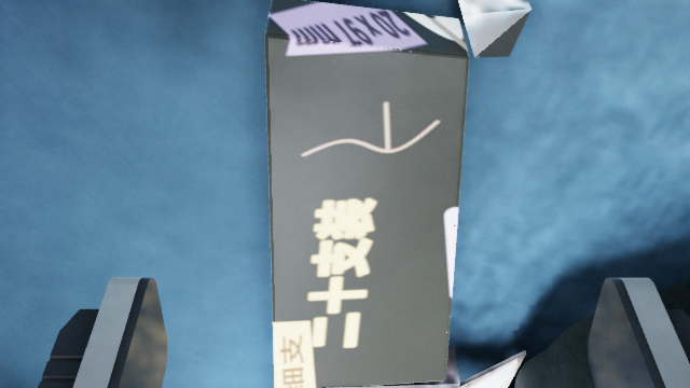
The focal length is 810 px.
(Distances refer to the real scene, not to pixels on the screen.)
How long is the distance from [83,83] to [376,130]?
0.073 m

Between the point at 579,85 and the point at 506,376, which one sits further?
the point at 506,376

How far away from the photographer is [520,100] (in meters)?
0.196

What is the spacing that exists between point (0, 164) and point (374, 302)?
4.05 inches

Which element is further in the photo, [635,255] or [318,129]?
[635,255]

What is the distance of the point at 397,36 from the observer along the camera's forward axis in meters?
0.170

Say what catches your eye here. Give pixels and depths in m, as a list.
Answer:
- small black box (325, 75): 0.169 m

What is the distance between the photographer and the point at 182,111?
0.649ft

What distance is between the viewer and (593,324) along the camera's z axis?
0.146 m

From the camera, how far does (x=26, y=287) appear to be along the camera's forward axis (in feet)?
0.765

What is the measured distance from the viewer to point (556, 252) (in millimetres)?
225

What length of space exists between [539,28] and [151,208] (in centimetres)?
11.0

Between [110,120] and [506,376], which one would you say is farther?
[506,376]

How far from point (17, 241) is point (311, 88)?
0.105m

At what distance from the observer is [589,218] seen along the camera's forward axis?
0.218m

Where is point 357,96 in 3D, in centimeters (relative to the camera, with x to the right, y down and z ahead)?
(0.3, -2.1, 17.2)

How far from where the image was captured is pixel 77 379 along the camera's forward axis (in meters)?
0.118

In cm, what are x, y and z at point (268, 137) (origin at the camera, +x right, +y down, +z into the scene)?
(-1.7, -1.3, 17.8)
